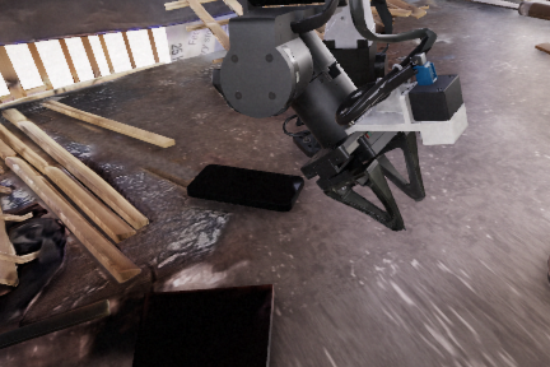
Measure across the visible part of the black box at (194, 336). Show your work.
Real span ≈ 12.8 cm
Edge pixels: (136, 341), (270, 331)
Span in pixels = √((270 - 136)² + (341 - 331)²) = 134 px
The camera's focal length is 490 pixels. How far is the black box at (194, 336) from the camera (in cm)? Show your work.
Distance from the camera = focal length · real span / span in pixels = 490 · 12.8 / 134 = 46.8 cm
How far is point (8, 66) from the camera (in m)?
1.71
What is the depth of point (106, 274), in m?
0.57
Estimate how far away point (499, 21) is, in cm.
112.9
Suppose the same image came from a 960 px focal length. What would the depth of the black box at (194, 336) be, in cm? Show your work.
Distance from the camera = focal length · real span / span in pixels = 960 · 12.8 / 134 = 91.7 cm
